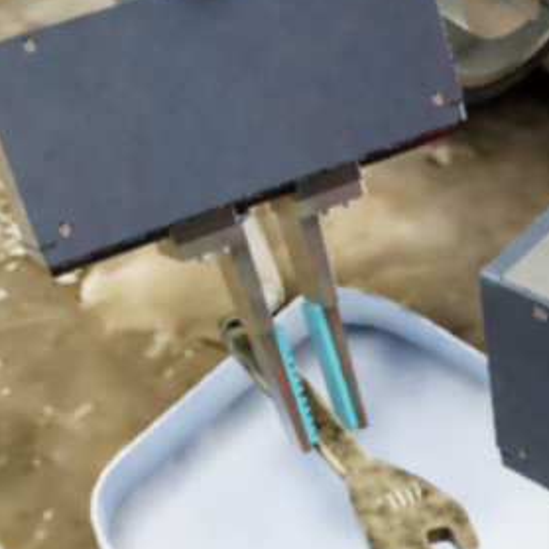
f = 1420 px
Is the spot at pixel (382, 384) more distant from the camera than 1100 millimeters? Nope
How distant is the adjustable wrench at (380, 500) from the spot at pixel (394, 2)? That's roughly 175 millimeters.
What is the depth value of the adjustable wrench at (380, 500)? The camera is 502 millimeters from the adjustable wrench at (380, 500).
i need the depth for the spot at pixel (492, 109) Its depth is about 788 millimeters.
